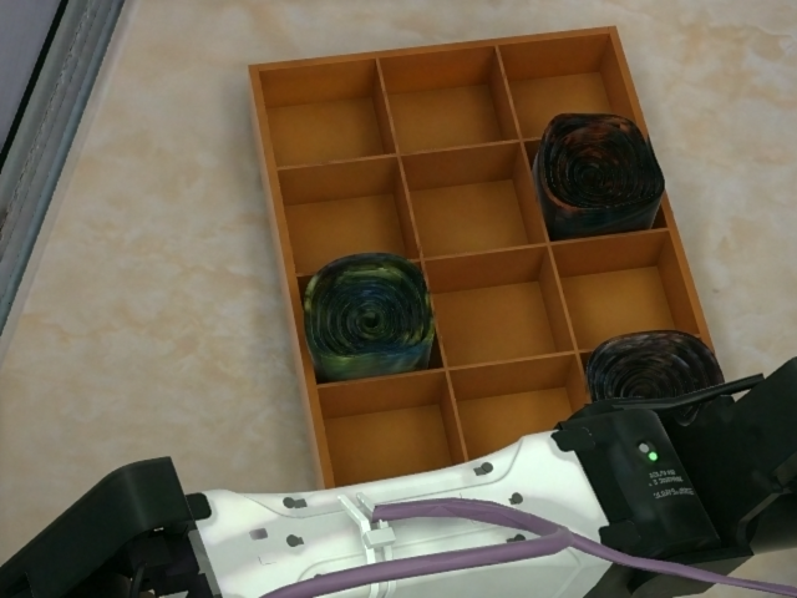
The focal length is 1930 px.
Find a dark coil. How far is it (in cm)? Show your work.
Location: (583, 178)
Edge pixels: (534, 180), (659, 165)
Apparent size = √((659 - 534)² + (180 - 165)²) = 126 px
Real size ≈ 8.4 cm
Depth = focal length · real size / apparent size = 1930 · 8.4 / 126 = 128.7 cm
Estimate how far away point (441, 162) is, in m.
1.328
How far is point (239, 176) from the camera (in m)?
1.354
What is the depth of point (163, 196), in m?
1.341
